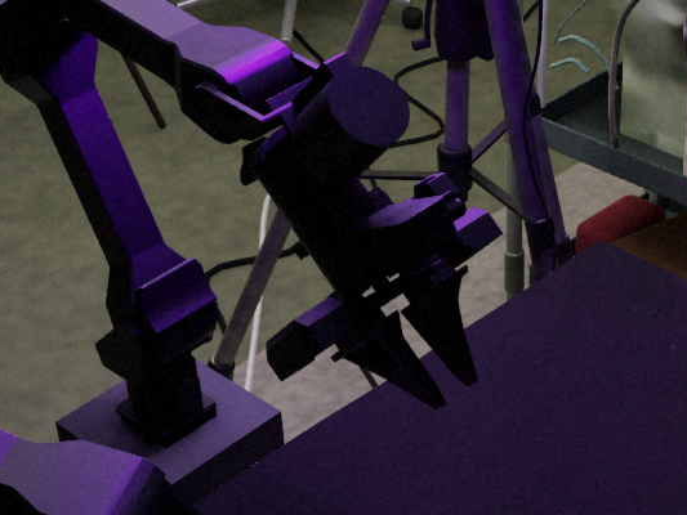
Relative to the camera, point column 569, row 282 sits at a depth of 154 cm.
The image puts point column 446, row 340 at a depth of 111 cm.
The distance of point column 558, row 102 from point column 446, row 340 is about 154 cm.
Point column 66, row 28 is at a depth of 127 cm.
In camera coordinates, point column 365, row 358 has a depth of 109 cm.
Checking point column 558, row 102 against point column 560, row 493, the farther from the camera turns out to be point column 558, row 102.
